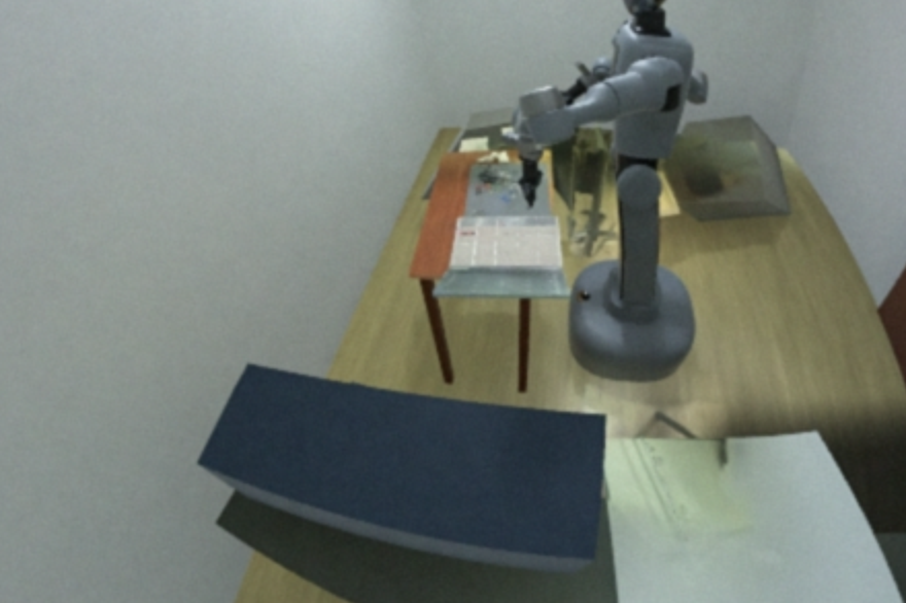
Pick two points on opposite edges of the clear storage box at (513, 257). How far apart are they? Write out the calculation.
True size ~ 32.9 cm
Edges: (451, 257), (562, 257)
Apparent size = 562 - 451 = 111 px
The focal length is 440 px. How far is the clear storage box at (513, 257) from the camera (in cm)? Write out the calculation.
Distance = focal length * true size / apparent size = 440 * 32.9 / 111 = 130.4 cm
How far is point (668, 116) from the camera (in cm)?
99.4
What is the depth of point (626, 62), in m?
0.946
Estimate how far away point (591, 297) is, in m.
1.712
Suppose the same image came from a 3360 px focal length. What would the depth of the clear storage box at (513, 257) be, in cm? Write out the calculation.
Distance = focal length * true size / apparent size = 3360 * 32.9 / 111 = 995.9 cm
